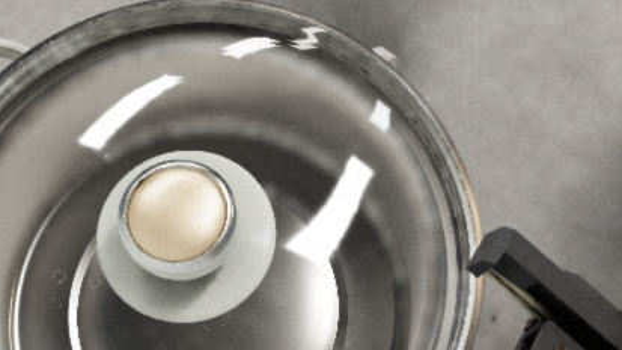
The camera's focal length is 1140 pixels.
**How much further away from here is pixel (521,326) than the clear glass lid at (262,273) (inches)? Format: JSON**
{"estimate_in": 6.3}

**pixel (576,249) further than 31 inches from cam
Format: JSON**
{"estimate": false}

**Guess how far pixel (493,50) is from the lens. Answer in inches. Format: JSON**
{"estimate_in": 25.6}

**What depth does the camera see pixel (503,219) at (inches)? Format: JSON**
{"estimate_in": 24.3}

